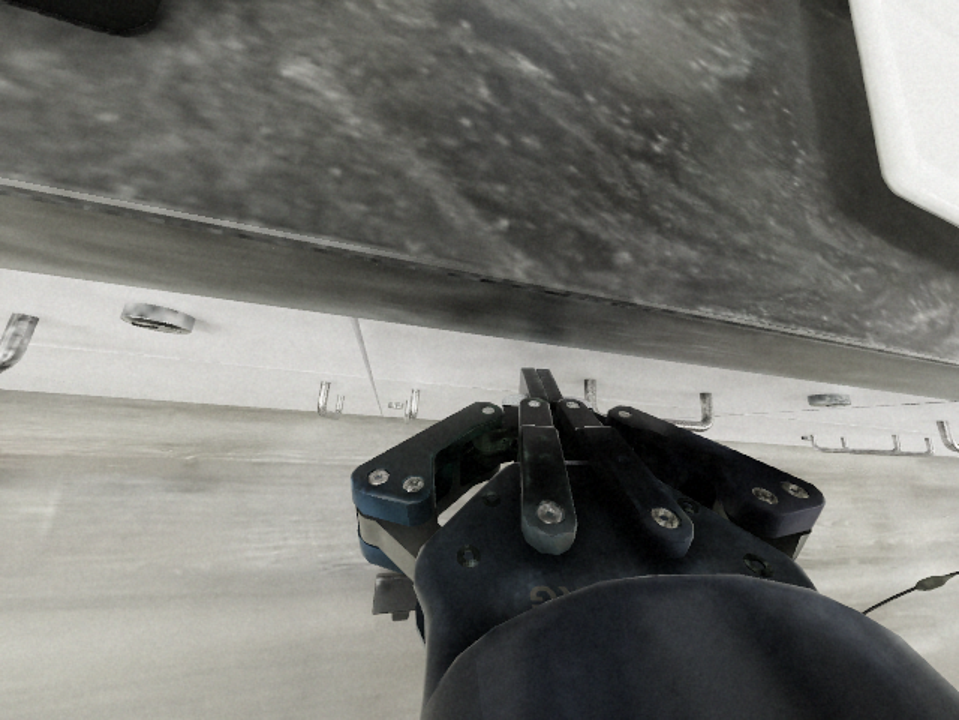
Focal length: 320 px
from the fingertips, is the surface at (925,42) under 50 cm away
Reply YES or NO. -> YES
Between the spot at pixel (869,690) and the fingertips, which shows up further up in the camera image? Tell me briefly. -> The fingertips are further up in the camera image.
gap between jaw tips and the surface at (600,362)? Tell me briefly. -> 3.8 cm from the fingertips.
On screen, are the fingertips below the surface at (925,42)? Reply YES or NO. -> YES.
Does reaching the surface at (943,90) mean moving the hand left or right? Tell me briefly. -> Going by the photo, right.
